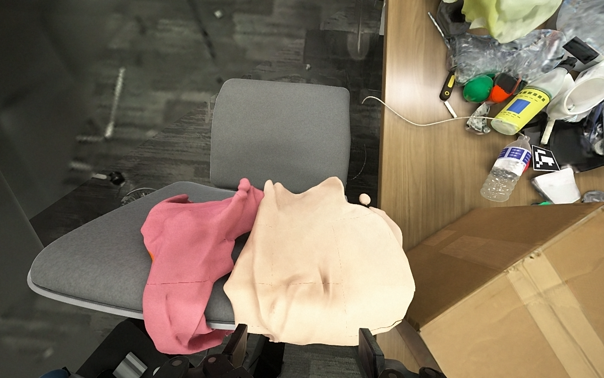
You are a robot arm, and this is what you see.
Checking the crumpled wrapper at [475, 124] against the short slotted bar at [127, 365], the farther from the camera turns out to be the crumpled wrapper.
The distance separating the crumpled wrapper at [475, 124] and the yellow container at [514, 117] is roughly seven centimetres.
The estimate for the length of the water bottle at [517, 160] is seventeen centimetres.
